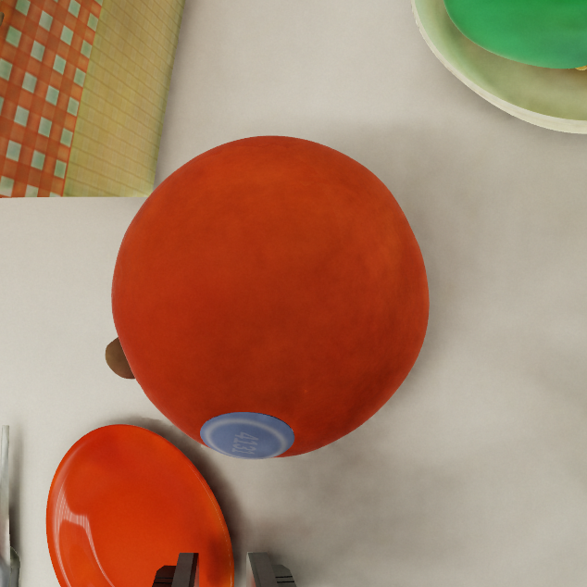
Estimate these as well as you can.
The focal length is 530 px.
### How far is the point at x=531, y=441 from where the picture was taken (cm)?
About 13.8 centimetres.

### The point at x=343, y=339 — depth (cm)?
10.5 centimetres or so.

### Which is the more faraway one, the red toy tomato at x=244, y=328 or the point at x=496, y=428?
The point at x=496, y=428 is deeper.

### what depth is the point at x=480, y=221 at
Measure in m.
Looks like 0.152 metres.

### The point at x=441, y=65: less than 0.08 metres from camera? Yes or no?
no

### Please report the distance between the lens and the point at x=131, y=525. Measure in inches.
7.7 inches.

